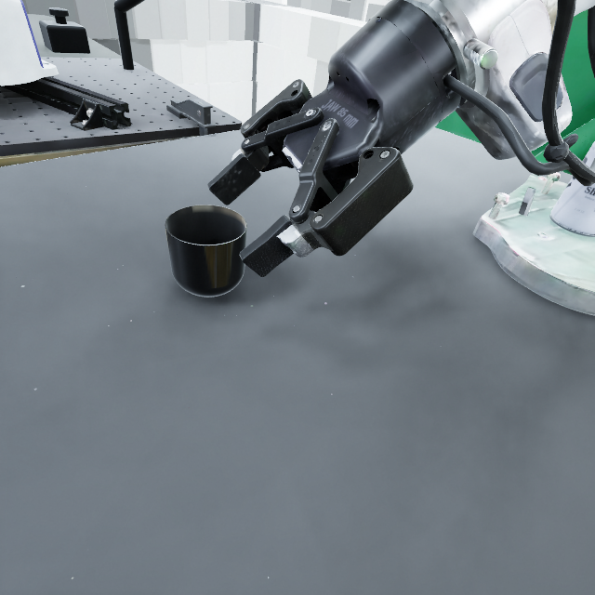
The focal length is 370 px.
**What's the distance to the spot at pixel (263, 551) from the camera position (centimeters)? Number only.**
15.8

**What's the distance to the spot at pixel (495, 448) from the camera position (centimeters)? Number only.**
20.9

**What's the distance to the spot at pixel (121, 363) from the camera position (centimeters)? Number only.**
22.1

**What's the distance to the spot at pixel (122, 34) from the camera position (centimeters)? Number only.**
71.5

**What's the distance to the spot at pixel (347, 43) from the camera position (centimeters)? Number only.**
21.7

